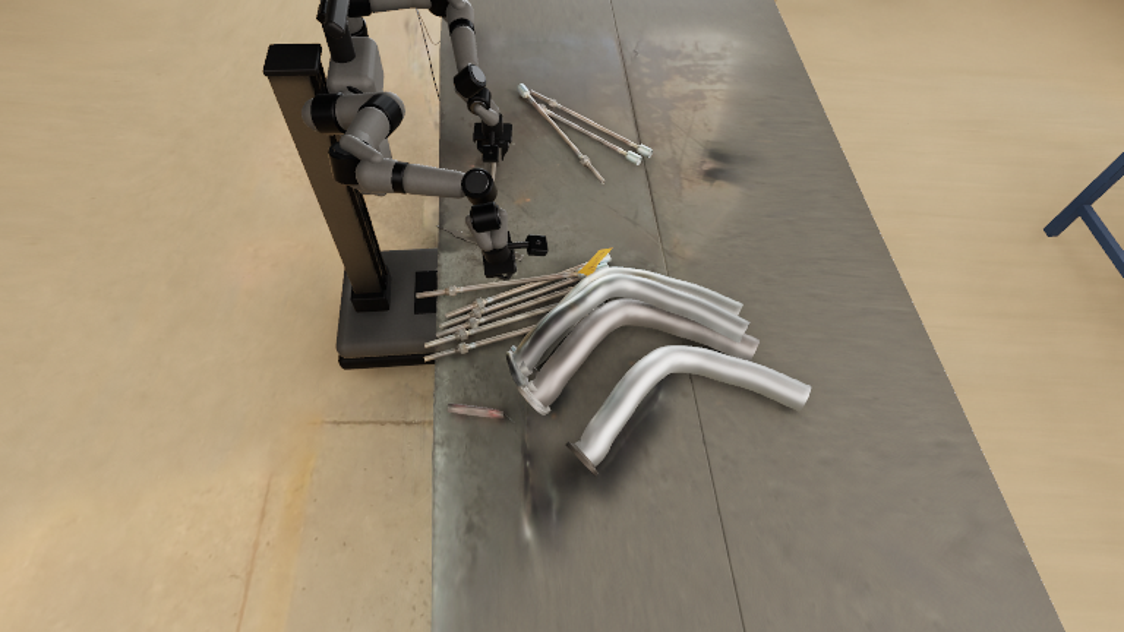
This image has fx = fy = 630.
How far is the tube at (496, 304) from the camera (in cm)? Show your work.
Real size ~ 35.2 cm
Opposite edges: (440, 326), (574, 276)
Apparent size = sqrt((574 - 440)**2 + (326 - 276)**2) = 143 px
Distance = focal length * real size / apparent size = 630 * 35.2 / 143 = 155.1 cm
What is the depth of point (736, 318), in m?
1.409
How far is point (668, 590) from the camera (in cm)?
120.1
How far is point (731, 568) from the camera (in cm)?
123.1
